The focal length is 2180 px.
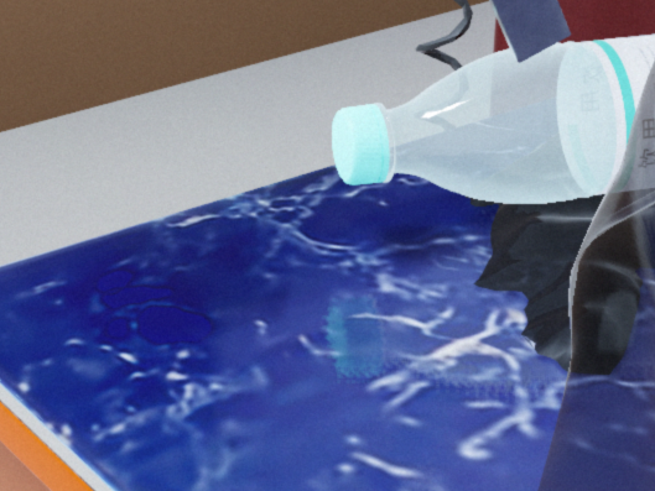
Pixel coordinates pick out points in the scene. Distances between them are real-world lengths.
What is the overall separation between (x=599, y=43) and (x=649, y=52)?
0.020 meters

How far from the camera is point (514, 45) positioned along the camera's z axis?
0.813 m

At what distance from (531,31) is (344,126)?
0.089 metres

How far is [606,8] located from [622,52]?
20.12 inches

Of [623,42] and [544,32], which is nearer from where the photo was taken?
[544,32]

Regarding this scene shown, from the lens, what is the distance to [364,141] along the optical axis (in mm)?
853

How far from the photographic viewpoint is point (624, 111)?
864mm

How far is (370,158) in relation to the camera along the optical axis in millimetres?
855

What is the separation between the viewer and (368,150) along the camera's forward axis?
85.3 centimetres

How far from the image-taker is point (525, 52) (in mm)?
816

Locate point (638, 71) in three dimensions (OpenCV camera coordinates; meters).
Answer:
(0.124, -0.070, 0.870)

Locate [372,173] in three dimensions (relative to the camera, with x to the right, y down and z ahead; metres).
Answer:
(0.018, -0.028, 0.859)

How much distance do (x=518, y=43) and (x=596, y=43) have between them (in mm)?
80

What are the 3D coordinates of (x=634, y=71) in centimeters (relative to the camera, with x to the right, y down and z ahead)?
(12.3, -7.0, 87.0)

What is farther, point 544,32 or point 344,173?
point 344,173

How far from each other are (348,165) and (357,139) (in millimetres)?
13

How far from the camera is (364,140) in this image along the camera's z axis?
853 millimetres

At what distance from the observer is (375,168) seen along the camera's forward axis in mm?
858

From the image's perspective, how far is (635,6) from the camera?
1.374 meters

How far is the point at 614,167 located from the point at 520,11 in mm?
96

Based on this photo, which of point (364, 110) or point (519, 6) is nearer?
point (519, 6)
